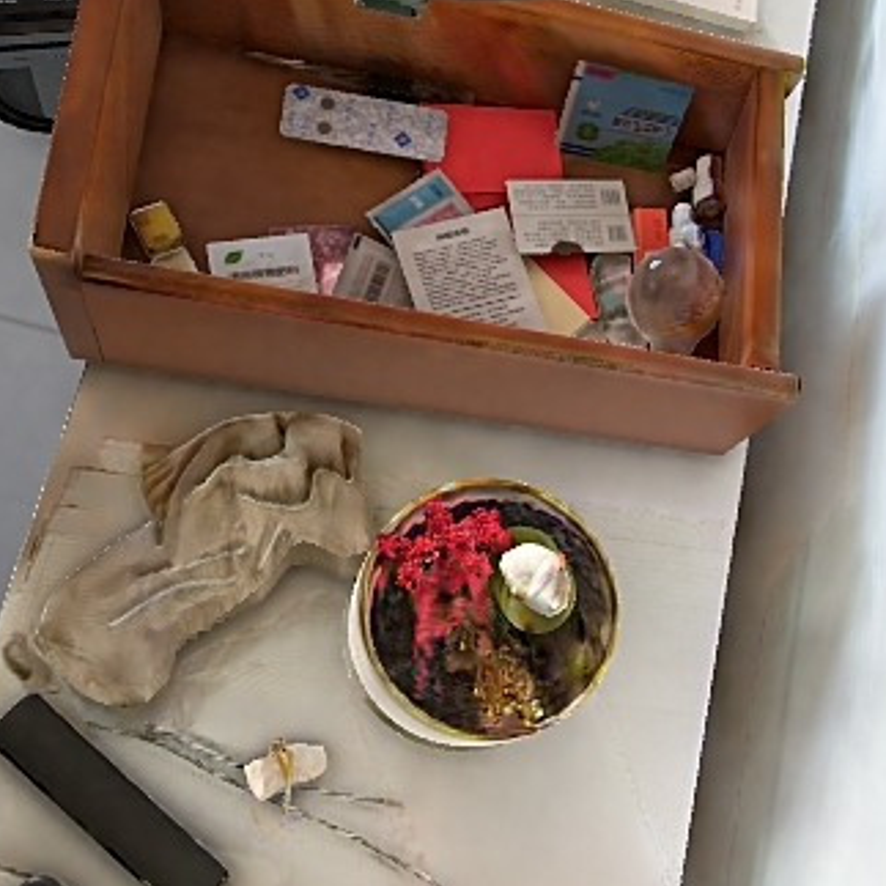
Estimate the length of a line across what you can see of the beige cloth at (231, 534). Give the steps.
True size ~ 20.9 cm
Edges: (43, 653), (359, 454)
Size in pixels = sqrt((359 - 43)**2 + (653 - 454)**2) = 373 px
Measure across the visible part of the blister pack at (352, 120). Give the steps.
True size ~ 10.7 cm
Edges: (282, 108), (446, 137)
Size in pixels = sqrt((446 - 282)**2 + (137 - 108)**2) = 167 px
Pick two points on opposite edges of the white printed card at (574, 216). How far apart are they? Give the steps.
True size ~ 7.9 cm
Edges: (513, 218), (627, 215)
Size in pixels = sqrt((627 - 513)**2 + (218 - 215)**2) = 114 px
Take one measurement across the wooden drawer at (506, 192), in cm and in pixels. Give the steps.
True size ~ 41.0 cm
Edges: (60, 98), (781, 251)
Size in pixels = sqrt((781 - 60)**2 + (251 - 98)**2) = 737 px
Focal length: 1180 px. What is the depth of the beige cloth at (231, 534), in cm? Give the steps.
Depth = focal length * true size / size in pixels = 1180 * 20.9 / 373 = 66.1 cm
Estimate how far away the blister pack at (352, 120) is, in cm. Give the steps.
Depth = focal length * true size / size in pixels = 1180 * 10.7 / 167 = 75.6 cm
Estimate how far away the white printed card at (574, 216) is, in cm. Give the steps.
Depth = focal length * true size / size in pixels = 1180 * 7.9 / 114 = 81.8 cm
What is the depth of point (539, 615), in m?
0.616
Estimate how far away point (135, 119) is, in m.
0.709
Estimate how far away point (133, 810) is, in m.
0.650
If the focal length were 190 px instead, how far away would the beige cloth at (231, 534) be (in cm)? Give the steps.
Depth = focal length * true size / size in pixels = 190 * 20.9 / 373 = 10.6 cm
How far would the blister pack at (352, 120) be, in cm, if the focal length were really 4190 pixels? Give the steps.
Depth = focal length * true size / size in pixels = 4190 * 10.7 / 167 = 268.5 cm
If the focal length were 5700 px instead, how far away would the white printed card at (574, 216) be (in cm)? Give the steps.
Depth = focal length * true size / size in pixels = 5700 * 7.9 / 114 = 395.0 cm
